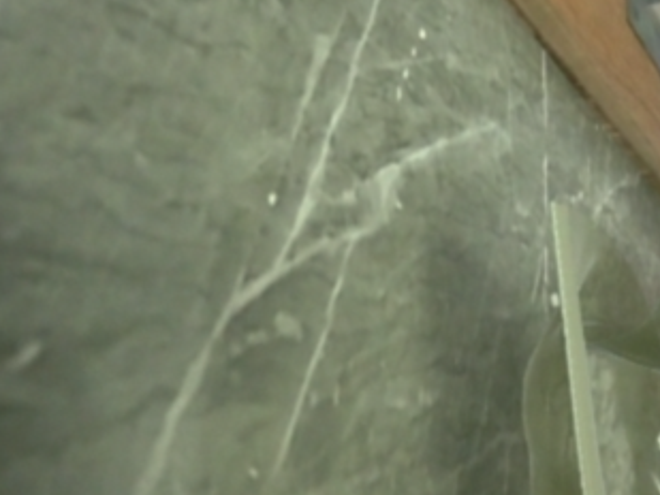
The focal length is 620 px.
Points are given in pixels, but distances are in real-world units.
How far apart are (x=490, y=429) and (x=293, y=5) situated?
14.8 centimetres

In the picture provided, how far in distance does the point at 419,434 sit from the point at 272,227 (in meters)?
0.078

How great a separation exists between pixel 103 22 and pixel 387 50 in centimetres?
9.7

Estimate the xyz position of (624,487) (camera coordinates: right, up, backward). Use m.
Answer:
(0.134, -0.106, -0.305)

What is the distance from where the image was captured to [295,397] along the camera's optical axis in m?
0.147

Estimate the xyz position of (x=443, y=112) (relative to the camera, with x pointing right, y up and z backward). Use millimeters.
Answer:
(39, 47, -209)

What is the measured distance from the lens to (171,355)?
0.401ft

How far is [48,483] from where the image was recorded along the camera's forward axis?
0.104 meters

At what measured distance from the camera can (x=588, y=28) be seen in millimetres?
291

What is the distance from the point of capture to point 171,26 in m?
0.125

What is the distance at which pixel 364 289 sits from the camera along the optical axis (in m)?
0.169

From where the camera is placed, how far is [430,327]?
192 millimetres

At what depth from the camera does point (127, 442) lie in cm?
11.4

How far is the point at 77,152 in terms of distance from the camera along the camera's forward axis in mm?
109

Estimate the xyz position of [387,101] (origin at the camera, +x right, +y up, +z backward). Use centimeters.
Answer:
(1.7, 4.5, -18.4)
